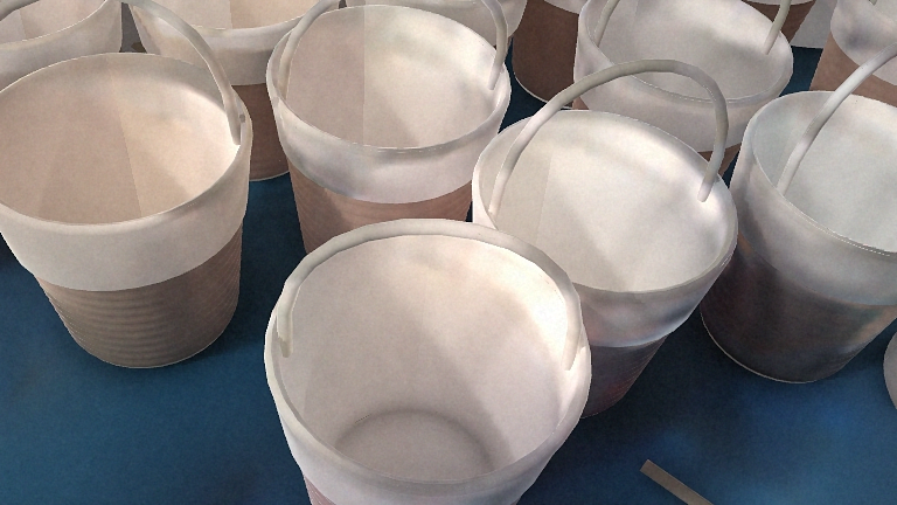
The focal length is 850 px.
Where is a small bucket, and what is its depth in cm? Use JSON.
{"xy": [400, 364], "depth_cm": 25.1}
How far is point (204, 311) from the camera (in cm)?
26.0
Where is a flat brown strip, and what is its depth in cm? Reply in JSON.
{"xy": [654, 471], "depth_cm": 26.3}
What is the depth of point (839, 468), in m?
0.273
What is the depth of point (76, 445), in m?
0.251
